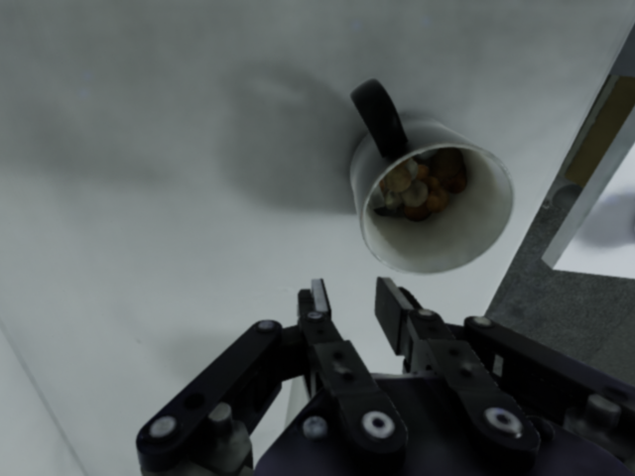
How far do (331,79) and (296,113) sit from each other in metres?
0.036

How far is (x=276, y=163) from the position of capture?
0.893 ft

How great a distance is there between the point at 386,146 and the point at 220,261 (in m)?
0.212

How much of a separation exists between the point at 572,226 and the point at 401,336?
48.7 centimetres

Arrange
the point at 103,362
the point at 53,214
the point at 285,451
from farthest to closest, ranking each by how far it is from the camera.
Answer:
the point at 103,362
the point at 53,214
the point at 285,451

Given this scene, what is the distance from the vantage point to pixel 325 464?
64 mm

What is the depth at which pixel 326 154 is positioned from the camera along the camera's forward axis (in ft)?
0.881

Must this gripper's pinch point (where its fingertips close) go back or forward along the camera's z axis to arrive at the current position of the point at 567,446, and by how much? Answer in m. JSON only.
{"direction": "back", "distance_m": 0.098}

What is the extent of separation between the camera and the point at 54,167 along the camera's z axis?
0.273 meters

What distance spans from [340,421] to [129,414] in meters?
0.554

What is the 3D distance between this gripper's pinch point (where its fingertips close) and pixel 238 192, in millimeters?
164

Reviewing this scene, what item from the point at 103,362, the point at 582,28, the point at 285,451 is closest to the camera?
the point at 285,451

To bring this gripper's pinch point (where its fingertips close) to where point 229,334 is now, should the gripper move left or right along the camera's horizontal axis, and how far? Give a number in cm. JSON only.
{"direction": "left", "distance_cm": 12.4}

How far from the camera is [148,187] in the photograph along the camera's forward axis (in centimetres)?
28.4

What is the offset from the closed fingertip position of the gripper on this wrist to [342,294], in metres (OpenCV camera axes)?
(0.010, 0.030, 0.178)

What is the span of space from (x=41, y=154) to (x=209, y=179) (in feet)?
0.499

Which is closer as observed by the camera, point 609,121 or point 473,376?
point 473,376

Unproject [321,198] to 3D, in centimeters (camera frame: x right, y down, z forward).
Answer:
(0.3, -3.6, 28.9)

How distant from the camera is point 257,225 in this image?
0.304 meters

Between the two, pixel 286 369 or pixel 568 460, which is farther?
pixel 286 369

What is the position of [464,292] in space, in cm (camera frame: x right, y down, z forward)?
(15.2, 5.6, 34.3)

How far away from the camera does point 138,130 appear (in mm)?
257

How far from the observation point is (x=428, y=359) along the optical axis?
98 millimetres

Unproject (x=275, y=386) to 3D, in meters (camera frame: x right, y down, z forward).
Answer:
(-0.016, 0.053, 0.114)

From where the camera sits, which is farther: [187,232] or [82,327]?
[82,327]

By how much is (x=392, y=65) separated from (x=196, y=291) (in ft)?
0.940

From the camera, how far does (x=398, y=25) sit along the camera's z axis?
22.3cm
